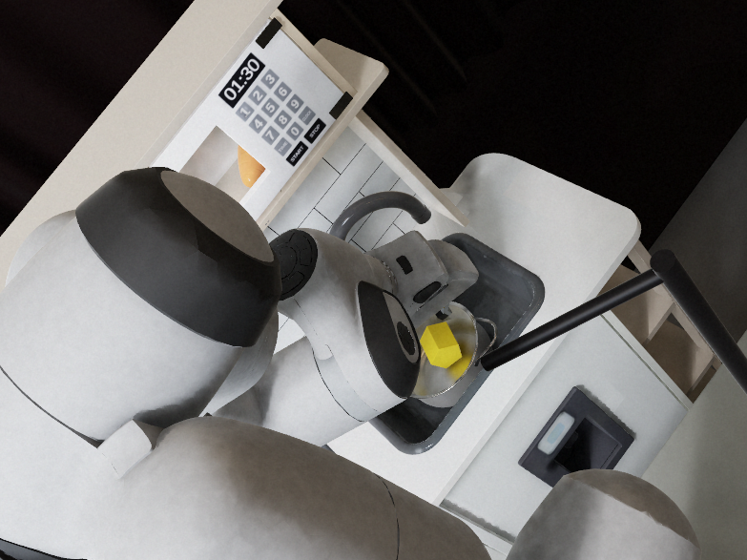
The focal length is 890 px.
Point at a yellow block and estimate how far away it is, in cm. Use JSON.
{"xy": [434, 348], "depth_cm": 103.8}
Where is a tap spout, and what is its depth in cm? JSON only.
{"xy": [346, 216], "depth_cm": 98.9}
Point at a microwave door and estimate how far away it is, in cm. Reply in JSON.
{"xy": [253, 127], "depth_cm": 82.1}
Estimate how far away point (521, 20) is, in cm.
206.6
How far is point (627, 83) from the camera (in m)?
1.793
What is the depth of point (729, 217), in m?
1.525
